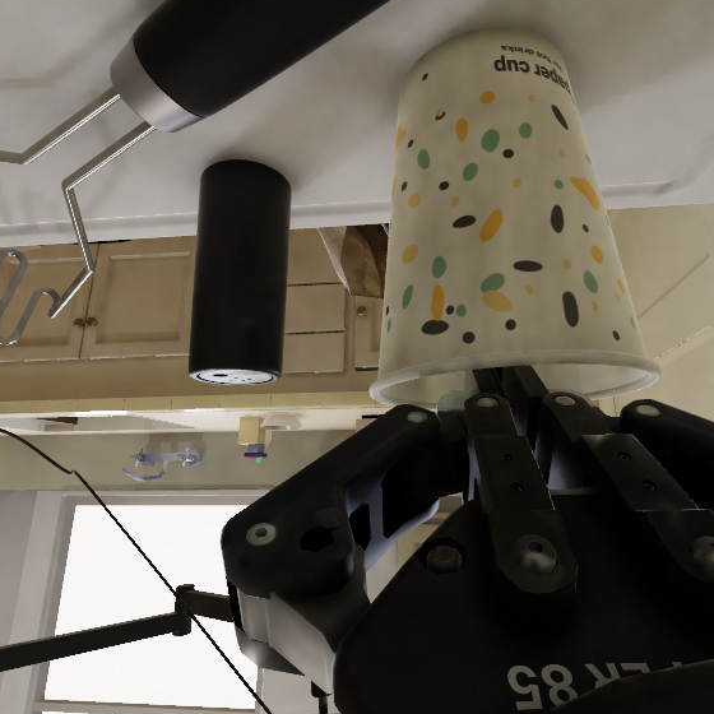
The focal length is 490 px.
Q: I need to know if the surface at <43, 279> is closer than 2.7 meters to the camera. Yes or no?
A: yes
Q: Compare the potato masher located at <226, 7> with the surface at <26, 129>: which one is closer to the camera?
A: potato masher located at <226, 7>
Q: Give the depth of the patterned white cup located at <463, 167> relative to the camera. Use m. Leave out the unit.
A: 0.135
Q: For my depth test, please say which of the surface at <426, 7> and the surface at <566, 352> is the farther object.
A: surface at <426, 7>
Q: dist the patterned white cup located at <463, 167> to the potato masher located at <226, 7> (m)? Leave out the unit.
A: 0.071
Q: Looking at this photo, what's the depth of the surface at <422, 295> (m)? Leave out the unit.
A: 0.132
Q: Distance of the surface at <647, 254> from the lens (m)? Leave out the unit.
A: 0.889
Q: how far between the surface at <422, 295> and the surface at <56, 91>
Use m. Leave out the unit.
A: 0.154
